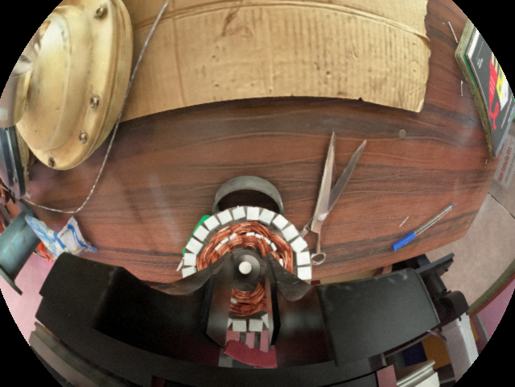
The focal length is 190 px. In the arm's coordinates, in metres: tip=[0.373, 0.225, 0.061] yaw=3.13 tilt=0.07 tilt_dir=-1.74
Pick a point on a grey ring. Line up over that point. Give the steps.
Grey ring: pixel (233, 183)
Where the gripper would land: (249, 211)
Offset right in the picture ≈ -0.014 m
Offset up in the picture ≈ 0.021 m
Picture right, in the arm's axes = (cos(yaw), sin(yaw)) = (cos(3.13), sin(3.13)) = (-1.000, 0.012)
Picture up, in the arm's axes = (-sin(yaw), cos(yaw)) = (-0.012, -1.000)
Move = offset right × picture right + offset up × picture up = -0.014 × (-1.000, 0.012) + 0.021 × (-0.012, -1.000) = (0.014, -0.021) m
Goal = tip + move = (0.373, 0.225) + (0.014, -0.021) = (0.387, 0.204) m
Distance to move = √(0.014² + (-0.021)²) = 0.025 m
Lined up to begin with (within 0.02 m)? 0.025 ≥ 0.02, so no
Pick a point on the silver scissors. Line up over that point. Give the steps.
Silver scissors: pixel (327, 200)
Where the gripper would land: (249, 211)
Offset right in the picture ≈ 0.080 m
Offset up in the picture ≈ -0.003 m
Picture right, in the arm's axes = (cos(yaw), sin(yaw)) = (cos(3.13), sin(3.13)) = (-1.000, 0.012)
Picture up, in the arm's axes = (-sin(yaw), cos(yaw)) = (-0.012, -1.000)
Move = offset right × picture right + offset up × picture up = 0.080 × (-1.000, 0.012) + (-0.003) × (-0.012, -1.000) = (-0.080, 0.004) m
Goal = tip + move = (0.373, 0.225) + (-0.080, 0.004) = (0.293, 0.229) m
Distance to move = √((-0.080)² + 0.004²) = 0.080 m
Lined up to begin with (within 0.02 m)? 0.080 ≥ 0.02, so no
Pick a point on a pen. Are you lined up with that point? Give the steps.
Pen: pixel (438, 214)
Where the gripper would land: (249, 211)
Offset right in the picture ≈ 0.308 m
Offset up in the picture ≈ -0.037 m
Picture right, in the arm's axes = (cos(yaw), sin(yaw)) = (cos(3.13), sin(3.13)) = (-1.000, 0.012)
Picture up, in the arm's axes = (-sin(yaw), cos(yaw)) = (-0.012, -1.000)
Move = offset right × picture right + offset up × picture up = 0.308 × (-1.000, 0.012) + (-0.037) × (-0.012, -1.000) = (-0.308, 0.041) m
Goal = tip + move = (0.373, 0.225) + (-0.308, 0.041) = (0.065, 0.266) m
Distance to move = √((-0.308)² + 0.041²) = 0.311 m
Lined up (within 0.02 m)? 0.311 ≥ 0.02, so no
